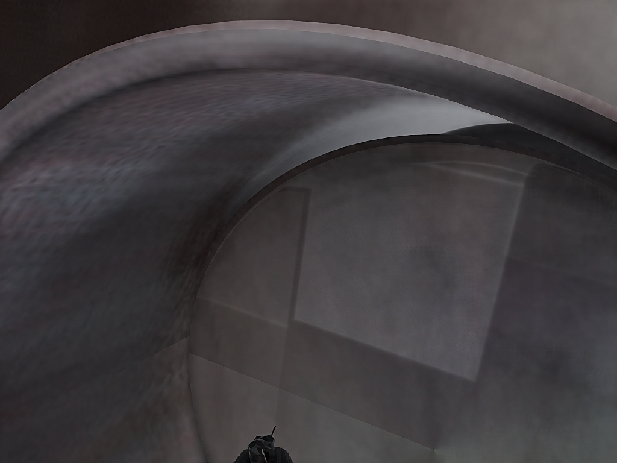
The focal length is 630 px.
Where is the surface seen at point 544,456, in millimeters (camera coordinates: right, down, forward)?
(93, 89, 249)

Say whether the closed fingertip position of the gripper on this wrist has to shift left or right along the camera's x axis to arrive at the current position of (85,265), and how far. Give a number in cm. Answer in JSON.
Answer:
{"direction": "left", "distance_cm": 7.2}

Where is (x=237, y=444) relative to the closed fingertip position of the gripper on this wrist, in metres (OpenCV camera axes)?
(-0.030, 0.071, 0.224)

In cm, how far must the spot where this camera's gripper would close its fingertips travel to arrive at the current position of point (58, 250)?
13.5

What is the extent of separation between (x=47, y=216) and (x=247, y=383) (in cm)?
15.3

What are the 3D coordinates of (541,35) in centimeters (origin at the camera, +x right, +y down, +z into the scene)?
(13.5, -11.4, 36.6)

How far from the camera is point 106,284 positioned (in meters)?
0.24

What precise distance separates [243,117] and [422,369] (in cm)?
13.6

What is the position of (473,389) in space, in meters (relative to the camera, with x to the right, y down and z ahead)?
(0.067, 0.064, 0.256)

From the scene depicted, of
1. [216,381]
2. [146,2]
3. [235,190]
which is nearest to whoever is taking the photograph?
[235,190]

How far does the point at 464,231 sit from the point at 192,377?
16.1 centimetres

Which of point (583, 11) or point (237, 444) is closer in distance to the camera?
point (237, 444)

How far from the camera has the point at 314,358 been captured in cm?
28.6

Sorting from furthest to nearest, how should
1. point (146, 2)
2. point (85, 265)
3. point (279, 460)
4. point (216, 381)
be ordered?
point (146, 2)
point (216, 381)
point (85, 265)
point (279, 460)

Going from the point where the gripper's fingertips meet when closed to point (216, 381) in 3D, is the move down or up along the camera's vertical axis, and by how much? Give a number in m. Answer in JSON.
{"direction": "down", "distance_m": 0.038}

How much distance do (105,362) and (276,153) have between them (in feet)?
0.37

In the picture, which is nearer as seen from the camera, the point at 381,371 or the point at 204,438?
the point at 381,371

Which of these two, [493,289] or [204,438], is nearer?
[493,289]

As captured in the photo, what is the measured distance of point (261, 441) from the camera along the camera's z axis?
8.2 cm

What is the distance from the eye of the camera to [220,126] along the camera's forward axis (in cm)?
18.9

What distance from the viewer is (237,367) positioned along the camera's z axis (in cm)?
30.7

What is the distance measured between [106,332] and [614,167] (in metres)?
0.22

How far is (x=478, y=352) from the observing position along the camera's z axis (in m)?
0.25

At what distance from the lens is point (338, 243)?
26.6cm

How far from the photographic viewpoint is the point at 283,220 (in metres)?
0.28

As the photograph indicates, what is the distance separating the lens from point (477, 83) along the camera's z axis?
0.297 feet

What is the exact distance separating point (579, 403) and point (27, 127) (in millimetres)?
211
